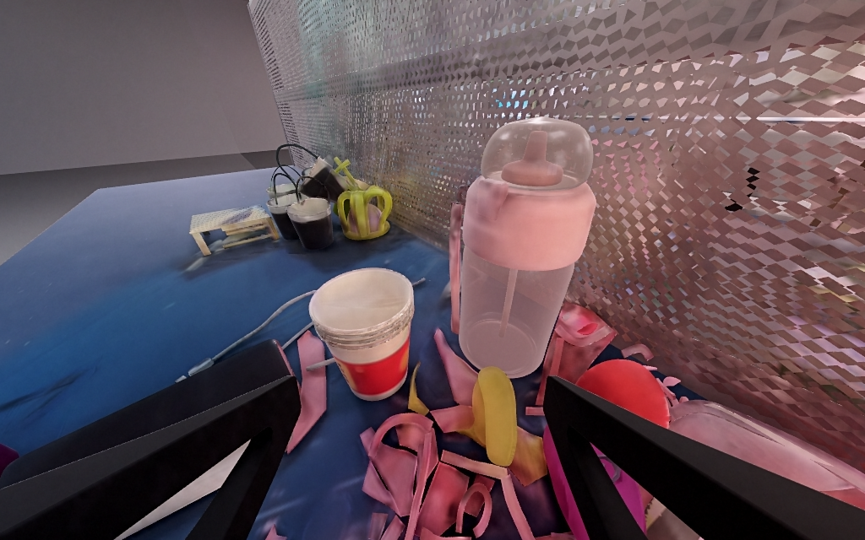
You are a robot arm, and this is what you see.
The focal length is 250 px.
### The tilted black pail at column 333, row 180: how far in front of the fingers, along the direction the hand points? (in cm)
Roughly 40.1 centimetres ahead of the tips.

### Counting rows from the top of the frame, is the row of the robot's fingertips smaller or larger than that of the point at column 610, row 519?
The row number is smaller for the robot's fingertips.

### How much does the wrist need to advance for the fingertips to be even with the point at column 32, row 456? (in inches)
2.0 inches or so.

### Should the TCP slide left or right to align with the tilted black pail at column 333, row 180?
Left.

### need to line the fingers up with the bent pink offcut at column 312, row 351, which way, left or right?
Left, that's it.

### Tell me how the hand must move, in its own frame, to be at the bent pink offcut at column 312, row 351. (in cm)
You'd move 11.8 centimetres to the left, 8.5 centimetres down and 15.1 centimetres forward.

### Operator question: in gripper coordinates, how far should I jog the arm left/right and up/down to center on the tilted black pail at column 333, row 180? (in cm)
The alignment correction needed for the tilted black pail at column 333, row 180 in the end effector's frame is 17.3 centimetres to the left and 9.7 centimetres up.

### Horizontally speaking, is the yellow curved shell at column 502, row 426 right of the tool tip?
Yes

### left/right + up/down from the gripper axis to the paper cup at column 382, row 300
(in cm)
To center the paper cup at column 382, row 300 on the tool axis, the gripper moves 4.2 centimetres to the left and 2.6 centimetres down.

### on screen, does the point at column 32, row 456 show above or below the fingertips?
The point at column 32, row 456 appears below the fingertips in the image.

